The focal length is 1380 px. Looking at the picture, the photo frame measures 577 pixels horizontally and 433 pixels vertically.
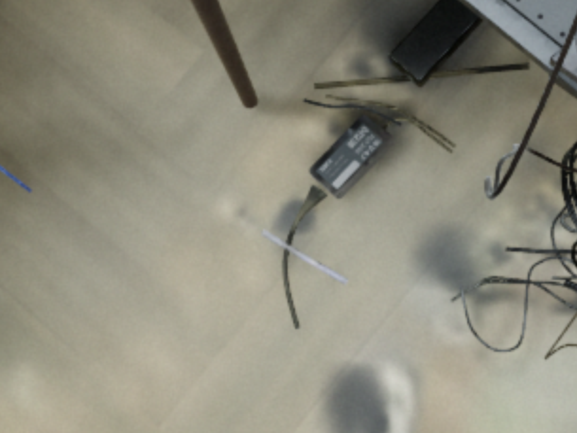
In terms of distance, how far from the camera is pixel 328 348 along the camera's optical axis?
91.06 inches

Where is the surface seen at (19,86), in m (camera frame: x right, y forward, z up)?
(-0.484, 2.478, 0.235)

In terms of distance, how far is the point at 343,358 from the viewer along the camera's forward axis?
2.307m

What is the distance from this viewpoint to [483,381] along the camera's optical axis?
2.268 m

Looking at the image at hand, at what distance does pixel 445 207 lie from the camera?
2.329m

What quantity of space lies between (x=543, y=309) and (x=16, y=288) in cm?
90.8

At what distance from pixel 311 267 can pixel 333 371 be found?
18.1 centimetres

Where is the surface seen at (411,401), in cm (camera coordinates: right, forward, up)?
(20.3, 227.8, -30.6)

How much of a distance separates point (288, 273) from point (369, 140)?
0.263 meters

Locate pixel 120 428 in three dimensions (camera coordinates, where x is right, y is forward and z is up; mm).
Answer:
(-287, 2338, -362)

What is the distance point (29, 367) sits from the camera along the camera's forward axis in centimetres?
238.0

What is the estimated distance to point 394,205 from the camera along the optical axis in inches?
92.21

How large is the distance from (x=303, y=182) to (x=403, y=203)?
0.176m

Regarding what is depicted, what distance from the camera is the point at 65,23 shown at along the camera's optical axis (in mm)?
2488

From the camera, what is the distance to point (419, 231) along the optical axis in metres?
2.328

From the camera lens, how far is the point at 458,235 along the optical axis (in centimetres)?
231.7
